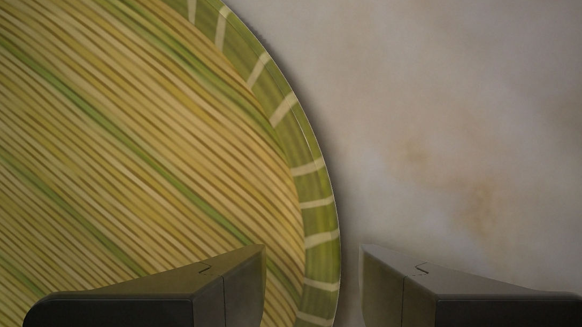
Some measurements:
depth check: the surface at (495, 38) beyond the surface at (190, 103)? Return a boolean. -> false
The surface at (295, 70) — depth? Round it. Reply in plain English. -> The depth of the surface at (295, 70) is 19 cm.
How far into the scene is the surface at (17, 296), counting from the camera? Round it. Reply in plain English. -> The distance between the lens and the surface at (17, 296) is 26 cm.
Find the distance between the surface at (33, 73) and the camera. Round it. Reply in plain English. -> The surface at (33, 73) appears at a camera distance of 22 cm.
